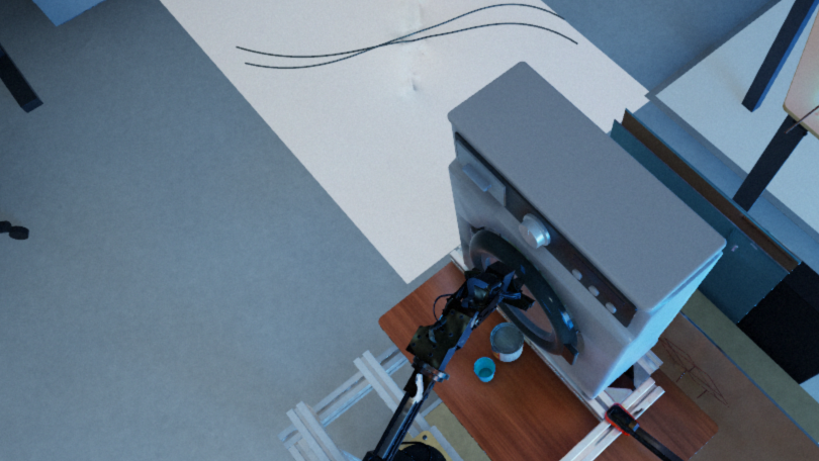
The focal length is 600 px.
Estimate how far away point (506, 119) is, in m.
0.814
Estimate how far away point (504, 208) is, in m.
0.877
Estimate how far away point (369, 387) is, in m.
1.233
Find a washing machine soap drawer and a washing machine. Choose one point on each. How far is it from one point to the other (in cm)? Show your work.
Washing machine soap drawer: at (481, 175), depth: about 84.5 cm
Washing machine: at (579, 188), depth: about 77.5 cm
Offset in the image plane: about 13.2 cm
Depth offset = 84.5 - 77.5 = 7.0 cm
Straight-line distance = sqrt(offset in the image plane^2 + depth offset^2) = sqrt(13.2^2 + 7.0^2) = 14.9 cm
